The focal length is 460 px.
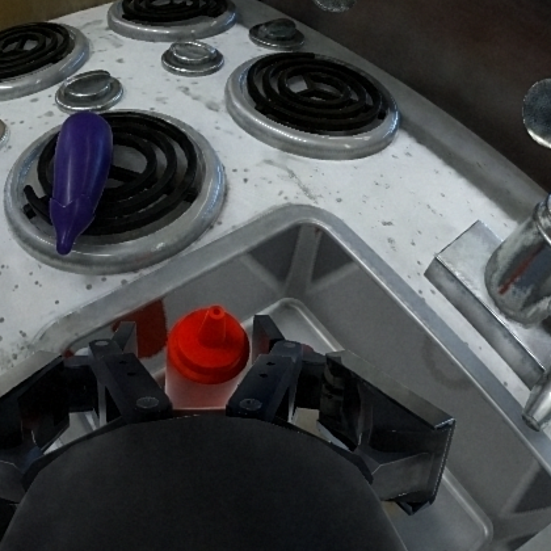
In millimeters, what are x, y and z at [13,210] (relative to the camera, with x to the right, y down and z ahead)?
(-143, -35, 222)

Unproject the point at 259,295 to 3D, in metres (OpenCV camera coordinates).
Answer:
(-0.010, 0.012, 0.281)

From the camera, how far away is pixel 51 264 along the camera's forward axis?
0.22 meters

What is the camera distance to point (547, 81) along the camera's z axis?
22.5 cm

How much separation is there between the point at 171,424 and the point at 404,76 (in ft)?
1.26

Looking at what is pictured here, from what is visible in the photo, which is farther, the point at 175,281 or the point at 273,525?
the point at 175,281

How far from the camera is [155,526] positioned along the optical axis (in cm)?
4.5

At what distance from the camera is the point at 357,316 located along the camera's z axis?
0.27 m

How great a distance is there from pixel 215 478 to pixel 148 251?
18.1cm

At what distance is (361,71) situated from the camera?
35.2 cm

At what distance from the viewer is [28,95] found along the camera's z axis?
0.30 m

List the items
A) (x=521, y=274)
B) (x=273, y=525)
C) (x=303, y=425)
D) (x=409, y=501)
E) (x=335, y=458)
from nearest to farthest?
1. (x=273, y=525)
2. (x=335, y=458)
3. (x=409, y=501)
4. (x=521, y=274)
5. (x=303, y=425)

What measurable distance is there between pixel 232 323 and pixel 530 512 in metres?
0.20

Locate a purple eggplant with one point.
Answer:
[95,141]

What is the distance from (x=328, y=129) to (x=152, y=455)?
269mm

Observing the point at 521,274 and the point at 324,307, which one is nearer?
the point at 521,274

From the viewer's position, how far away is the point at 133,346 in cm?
18.1

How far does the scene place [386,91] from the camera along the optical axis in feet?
1.11
